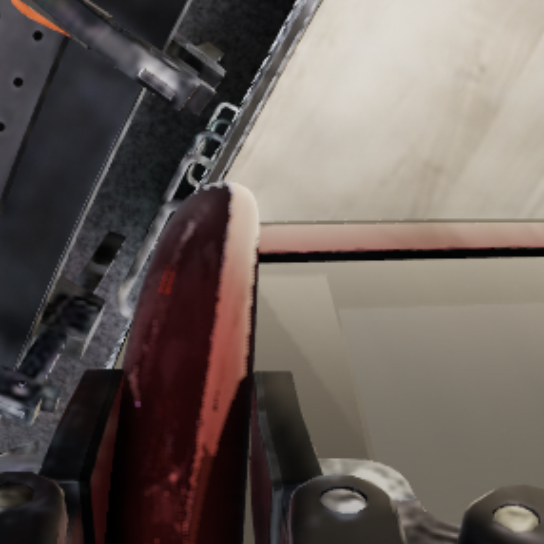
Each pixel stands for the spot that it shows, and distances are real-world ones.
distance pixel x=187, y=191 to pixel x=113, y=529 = 116.2 centimetres.
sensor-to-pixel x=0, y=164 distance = 29.7 centimetres.
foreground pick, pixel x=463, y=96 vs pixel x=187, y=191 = Pixel x=463, y=96.
